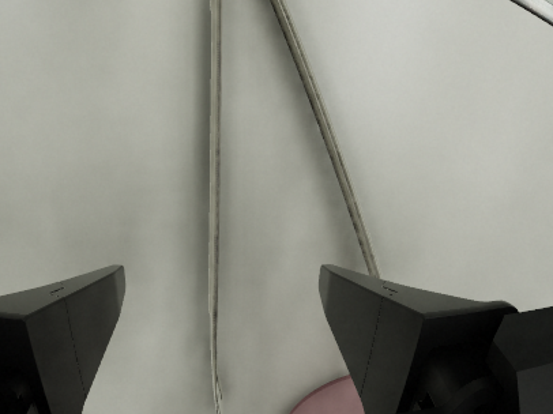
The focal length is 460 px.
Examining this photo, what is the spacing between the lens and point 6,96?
0.196 metres

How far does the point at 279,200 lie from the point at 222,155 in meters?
0.037

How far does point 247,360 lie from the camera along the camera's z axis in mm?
274

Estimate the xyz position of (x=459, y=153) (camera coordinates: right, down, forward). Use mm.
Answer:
(100, -27, 239)

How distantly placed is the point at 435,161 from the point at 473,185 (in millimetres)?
31

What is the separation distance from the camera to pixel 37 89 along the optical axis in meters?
0.197

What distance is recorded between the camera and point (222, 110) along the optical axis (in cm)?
21.4

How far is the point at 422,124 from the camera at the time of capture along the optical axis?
230 millimetres

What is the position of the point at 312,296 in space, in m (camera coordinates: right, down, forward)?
(0.021, 0.051, 0.261)

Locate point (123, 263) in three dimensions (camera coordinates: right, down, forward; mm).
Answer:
(-81, 32, 238)

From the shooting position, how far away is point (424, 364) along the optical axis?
0.104m

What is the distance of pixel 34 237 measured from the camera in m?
0.226

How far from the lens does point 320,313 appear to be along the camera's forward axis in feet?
0.874

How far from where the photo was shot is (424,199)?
24.6 cm

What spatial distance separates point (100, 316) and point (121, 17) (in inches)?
5.32
